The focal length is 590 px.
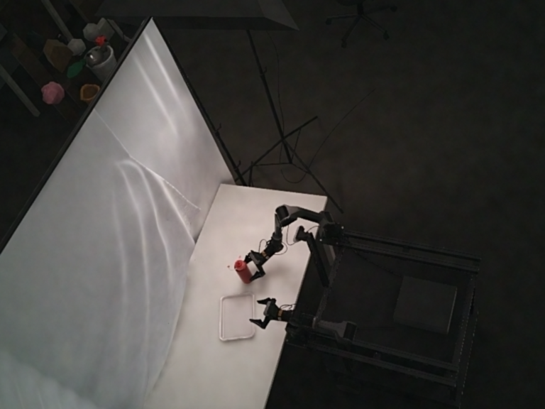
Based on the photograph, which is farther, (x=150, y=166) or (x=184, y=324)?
(x=184, y=324)

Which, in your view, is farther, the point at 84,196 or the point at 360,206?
the point at 360,206

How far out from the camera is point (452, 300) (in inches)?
112.67

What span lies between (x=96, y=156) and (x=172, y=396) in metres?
1.30

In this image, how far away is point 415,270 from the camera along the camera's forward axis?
306.9 centimetres

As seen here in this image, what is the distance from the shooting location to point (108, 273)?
265.1cm

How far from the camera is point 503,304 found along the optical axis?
3.60 meters

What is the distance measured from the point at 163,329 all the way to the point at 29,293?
0.94 m

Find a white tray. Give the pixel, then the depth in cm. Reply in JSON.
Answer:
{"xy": [236, 312], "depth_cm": 316.7}

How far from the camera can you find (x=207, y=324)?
10.404ft

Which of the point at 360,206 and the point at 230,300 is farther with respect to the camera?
the point at 360,206

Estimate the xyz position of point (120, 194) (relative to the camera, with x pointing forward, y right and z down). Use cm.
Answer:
(265.6, -68.1, -4.3)

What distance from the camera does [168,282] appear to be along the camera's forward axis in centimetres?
305.7

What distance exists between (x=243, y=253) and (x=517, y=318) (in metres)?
1.69

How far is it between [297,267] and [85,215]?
1.23 metres

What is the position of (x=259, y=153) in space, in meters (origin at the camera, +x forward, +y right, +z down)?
(4.744, -0.105, -0.413)

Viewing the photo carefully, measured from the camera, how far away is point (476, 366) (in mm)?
3441

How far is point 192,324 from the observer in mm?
3190
